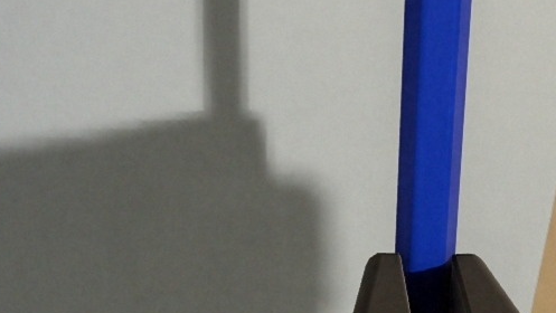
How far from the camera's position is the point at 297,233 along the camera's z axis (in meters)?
0.211

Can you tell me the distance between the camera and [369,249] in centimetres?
21.2

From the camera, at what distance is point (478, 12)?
193 mm

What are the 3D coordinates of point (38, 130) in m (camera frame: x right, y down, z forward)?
(-0.041, -0.004, 0.202)

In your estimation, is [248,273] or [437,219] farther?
[248,273]

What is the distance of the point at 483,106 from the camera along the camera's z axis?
7.88 inches

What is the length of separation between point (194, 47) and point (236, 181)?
0.084 ft

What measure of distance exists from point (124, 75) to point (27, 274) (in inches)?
1.70

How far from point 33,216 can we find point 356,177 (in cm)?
5.7

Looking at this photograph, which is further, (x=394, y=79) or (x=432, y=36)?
(x=394, y=79)

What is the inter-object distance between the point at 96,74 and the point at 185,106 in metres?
0.016

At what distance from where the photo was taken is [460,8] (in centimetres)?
11.5

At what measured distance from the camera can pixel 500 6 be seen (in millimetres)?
192

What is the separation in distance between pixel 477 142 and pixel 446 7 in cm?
9.1

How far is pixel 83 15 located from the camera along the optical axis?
193 mm

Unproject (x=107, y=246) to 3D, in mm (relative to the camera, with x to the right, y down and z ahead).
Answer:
(-30, 16, 212)

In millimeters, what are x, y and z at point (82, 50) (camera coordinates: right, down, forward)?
(-32, -17, 196)

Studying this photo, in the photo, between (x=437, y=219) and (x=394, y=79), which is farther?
(x=394, y=79)

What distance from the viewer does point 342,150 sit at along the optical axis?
20.4 cm

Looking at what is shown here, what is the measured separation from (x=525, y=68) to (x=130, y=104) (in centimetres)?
6.6

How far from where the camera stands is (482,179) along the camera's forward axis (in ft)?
0.676
